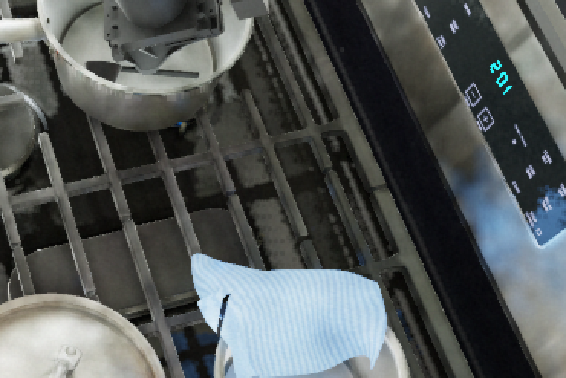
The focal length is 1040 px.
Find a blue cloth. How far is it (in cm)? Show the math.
Position in the image: (289, 323)
Edges: (203, 315), (384, 336)
Span in the image = sqrt((384 - 203)**2 + (336 - 315)**2) = 182 px
Actual span ~ 14.6 cm
Depth = focal length * actual span / span in the image = 1040 * 14.6 / 182 = 83.4 cm
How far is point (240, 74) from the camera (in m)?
1.11
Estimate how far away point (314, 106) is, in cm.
107.3
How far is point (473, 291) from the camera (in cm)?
94.9
